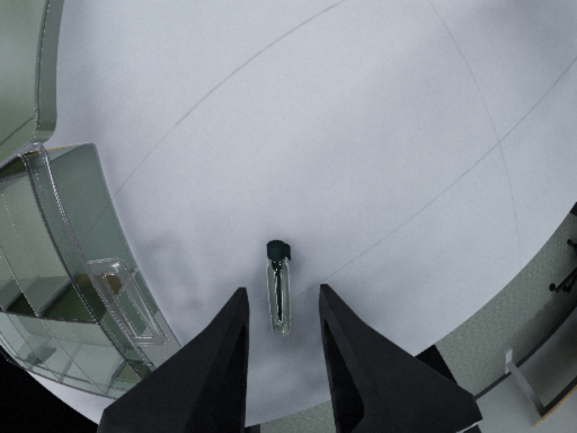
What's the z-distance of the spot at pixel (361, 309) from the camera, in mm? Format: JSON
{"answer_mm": 122}
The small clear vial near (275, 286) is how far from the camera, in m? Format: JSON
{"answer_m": 0.102}
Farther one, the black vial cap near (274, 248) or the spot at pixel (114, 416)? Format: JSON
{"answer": "black vial cap near (274, 248)"}
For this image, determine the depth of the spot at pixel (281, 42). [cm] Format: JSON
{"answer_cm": 7.6}
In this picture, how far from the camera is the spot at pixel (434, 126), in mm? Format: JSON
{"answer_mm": 89}
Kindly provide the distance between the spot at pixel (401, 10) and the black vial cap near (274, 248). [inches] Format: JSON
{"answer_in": 4.4}
